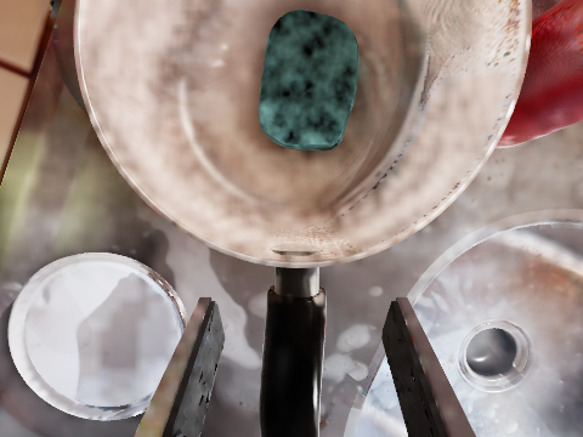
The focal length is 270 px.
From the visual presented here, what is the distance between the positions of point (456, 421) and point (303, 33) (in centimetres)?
17.7

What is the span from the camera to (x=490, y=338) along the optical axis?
377 mm

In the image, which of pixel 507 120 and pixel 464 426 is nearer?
pixel 464 426

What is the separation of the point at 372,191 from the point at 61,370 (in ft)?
0.851

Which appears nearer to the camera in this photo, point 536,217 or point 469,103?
point 469,103

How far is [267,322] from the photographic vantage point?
0.417 ft

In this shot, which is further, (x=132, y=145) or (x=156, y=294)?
(x=156, y=294)

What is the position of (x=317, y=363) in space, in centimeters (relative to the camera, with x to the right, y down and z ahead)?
(1.2, 6.6, 12.2)

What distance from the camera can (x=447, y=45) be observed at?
0.488ft

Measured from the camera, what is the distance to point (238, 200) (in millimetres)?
184

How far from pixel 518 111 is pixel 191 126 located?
0.624 ft

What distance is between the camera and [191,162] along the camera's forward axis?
0.179 metres

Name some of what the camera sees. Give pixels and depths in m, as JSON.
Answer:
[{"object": "white tub lid", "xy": [102, 368], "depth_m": 0.203}, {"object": "green sponge", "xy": [313, 106], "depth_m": 0.152}]

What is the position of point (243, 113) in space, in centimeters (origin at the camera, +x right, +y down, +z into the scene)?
(-3.2, -7.2, 18.4)

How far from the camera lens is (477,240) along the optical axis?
190 millimetres

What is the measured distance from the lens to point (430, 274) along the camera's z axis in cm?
19.3

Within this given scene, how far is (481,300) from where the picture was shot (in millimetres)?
336

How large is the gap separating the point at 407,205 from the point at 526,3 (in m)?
0.093
